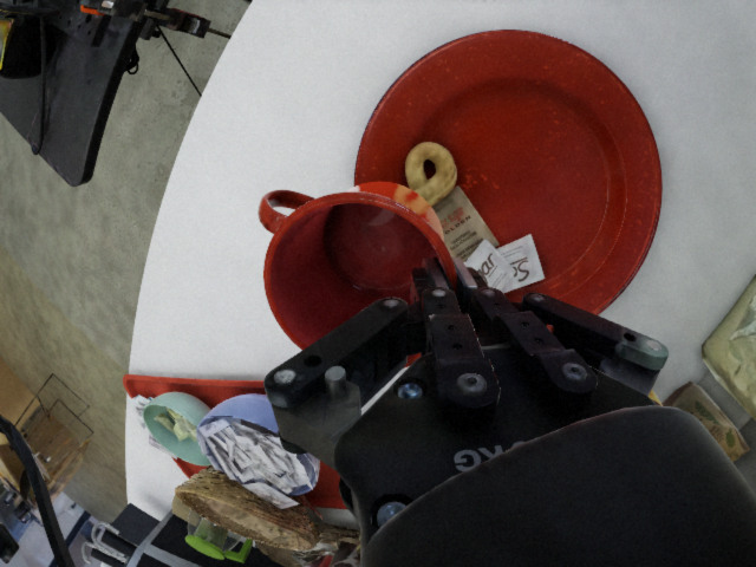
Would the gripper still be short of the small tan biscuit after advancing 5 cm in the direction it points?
yep

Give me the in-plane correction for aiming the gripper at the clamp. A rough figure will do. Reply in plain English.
You'd go 21 cm to the left and 20 cm up.

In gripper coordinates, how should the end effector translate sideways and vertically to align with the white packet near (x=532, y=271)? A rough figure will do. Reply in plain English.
Aligning the claw with the white packet near (x=532, y=271) in the gripper's own frame takes 10 cm to the right and 4 cm down.

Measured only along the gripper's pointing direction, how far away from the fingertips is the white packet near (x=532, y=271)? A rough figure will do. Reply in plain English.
Approximately 9 cm.

